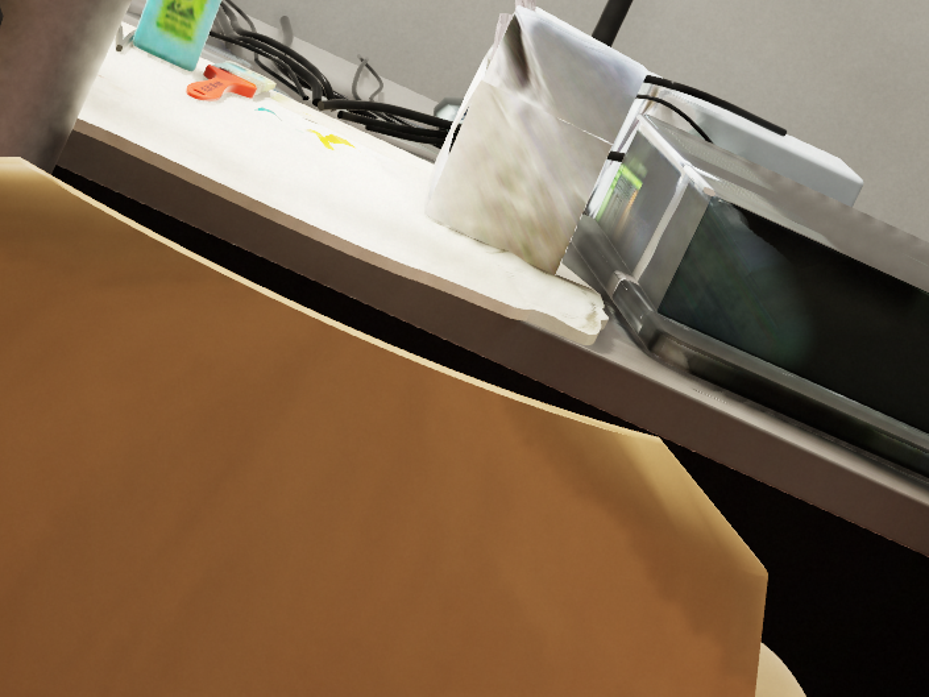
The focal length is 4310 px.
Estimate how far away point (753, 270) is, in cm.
274.9
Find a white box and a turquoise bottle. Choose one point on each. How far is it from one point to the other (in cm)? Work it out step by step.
White box: at (552, 69), depth ≈ 277.4 cm
Turquoise bottle: at (187, 25), depth ≈ 290.6 cm
Difference in the image plane ≈ 25.0 cm
Depth difference = 290.6 − 277.4 = 13.2 cm
Distance = √(difference in the image plane² + depth difference²) = √(25.0² + 13.2²) = 28.3 cm
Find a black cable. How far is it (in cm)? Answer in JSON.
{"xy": [668, 84], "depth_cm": 311.3}
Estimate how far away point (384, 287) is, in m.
2.586
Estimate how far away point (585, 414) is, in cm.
332.0
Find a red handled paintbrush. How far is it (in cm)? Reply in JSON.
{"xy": [231, 82], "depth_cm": 290.7}
